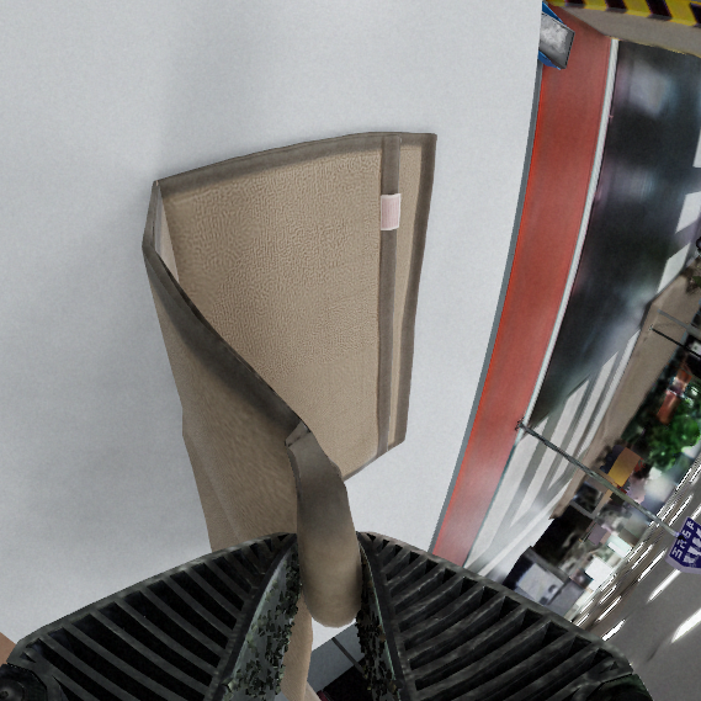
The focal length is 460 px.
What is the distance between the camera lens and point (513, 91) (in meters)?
0.354

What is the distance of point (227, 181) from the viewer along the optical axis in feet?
0.771

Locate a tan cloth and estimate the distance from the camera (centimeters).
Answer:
(308, 253), 29.6 centimeters

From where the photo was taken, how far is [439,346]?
46.5 centimetres

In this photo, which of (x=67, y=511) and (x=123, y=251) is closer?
(x=123, y=251)

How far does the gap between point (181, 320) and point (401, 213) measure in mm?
266

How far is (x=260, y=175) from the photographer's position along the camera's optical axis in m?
0.246

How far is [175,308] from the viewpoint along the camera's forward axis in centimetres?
10.2

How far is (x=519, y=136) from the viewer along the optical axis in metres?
0.389

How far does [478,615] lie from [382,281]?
318mm

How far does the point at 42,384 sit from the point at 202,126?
169 millimetres

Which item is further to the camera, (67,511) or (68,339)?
(67,511)

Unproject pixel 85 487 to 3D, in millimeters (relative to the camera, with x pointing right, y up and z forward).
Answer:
(-181, -92, 266)

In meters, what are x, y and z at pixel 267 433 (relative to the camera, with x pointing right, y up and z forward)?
(-0.016, -0.016, 0.085)

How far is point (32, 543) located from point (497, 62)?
528mm

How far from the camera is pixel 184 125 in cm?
20.8

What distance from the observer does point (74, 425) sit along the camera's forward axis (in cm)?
24.3

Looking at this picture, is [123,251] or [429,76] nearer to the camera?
[123,251]
